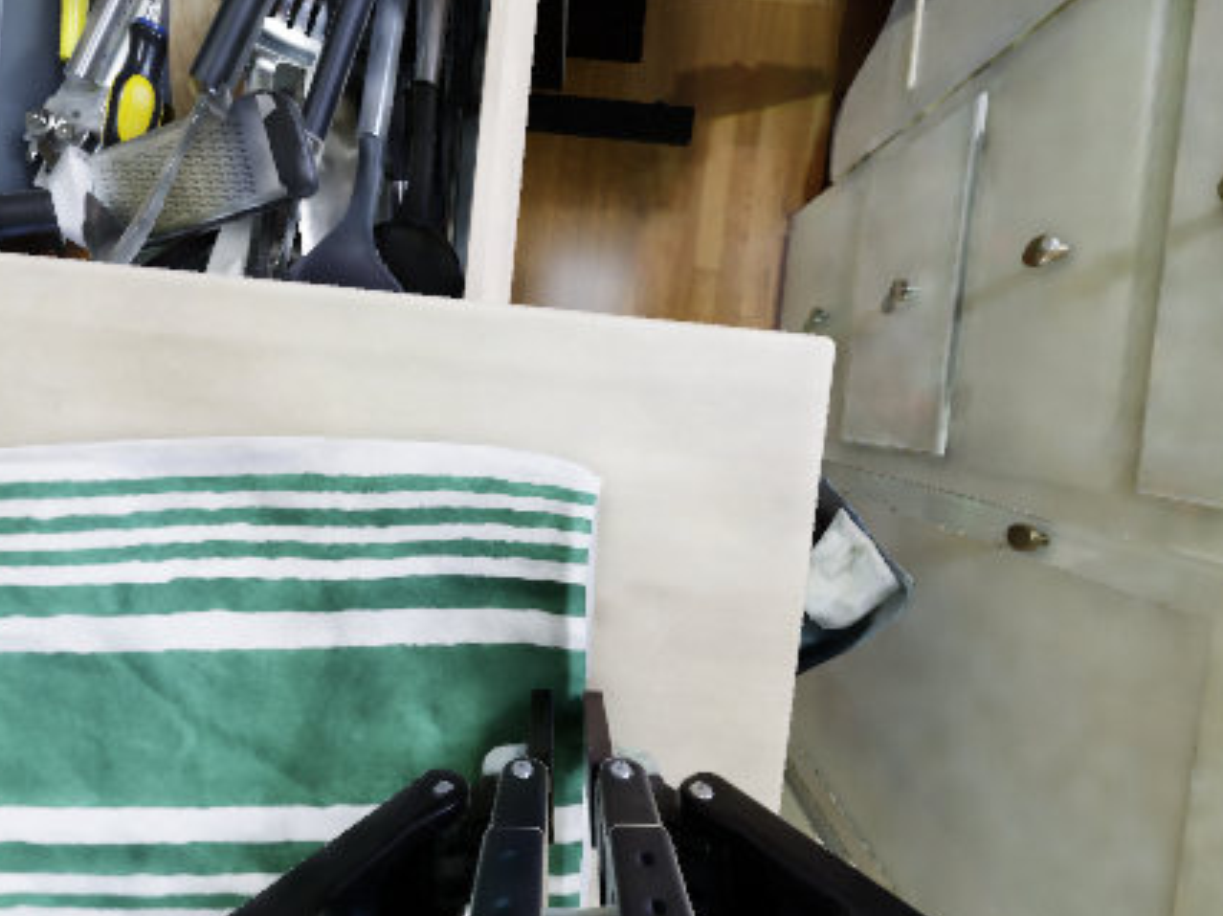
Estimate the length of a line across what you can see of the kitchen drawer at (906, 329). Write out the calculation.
Real size ≈ 45.5 cm
Endpoints: (892, 447), (930, 129)
Size in pixels = √((930 - 892)² + (447 - 129)²) = 320 px
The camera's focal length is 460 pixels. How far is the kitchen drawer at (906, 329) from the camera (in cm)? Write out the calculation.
Distance = focal length × real size / size in pixels = 460 × 45.5 / 320 = 65.4 cm
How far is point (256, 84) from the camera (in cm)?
28.4
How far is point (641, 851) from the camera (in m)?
0.084
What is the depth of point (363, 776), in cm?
15.7
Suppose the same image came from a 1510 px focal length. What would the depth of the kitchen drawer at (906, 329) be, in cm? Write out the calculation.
Distance = focal length × real size / size in pixels = 1510 × 45.5 / 320 = 214.7 cm
